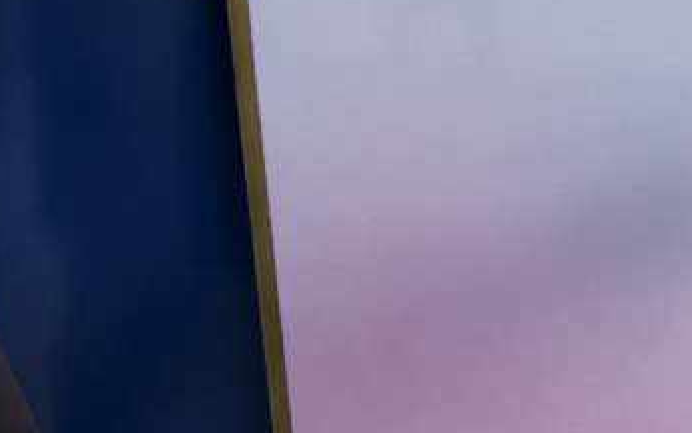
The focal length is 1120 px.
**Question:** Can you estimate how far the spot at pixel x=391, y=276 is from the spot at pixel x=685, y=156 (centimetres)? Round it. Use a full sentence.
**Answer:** Going straight from the spot at pixel x=685, y=156 to the spot at pixel x=391, y=276 covers 4 cm.

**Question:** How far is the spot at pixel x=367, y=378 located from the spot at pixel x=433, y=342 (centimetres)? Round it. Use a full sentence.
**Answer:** distance from the spot at pixel x=367, y=378 to the spot at pixel x=433, y=342 is roughly 1 cm

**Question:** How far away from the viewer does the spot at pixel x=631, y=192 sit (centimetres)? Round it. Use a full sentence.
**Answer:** The distance from the camera to the spot at pixel x=631, y=192 is 15 cm.

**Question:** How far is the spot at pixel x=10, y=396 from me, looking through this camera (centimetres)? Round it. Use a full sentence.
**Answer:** The range from the camera to the spot at pixel x=10, y=396 is 12 cm.

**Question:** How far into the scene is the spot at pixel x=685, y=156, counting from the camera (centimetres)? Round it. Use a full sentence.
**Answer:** The spot at pixel x=685, y=156 is at a depth of 15 cm.

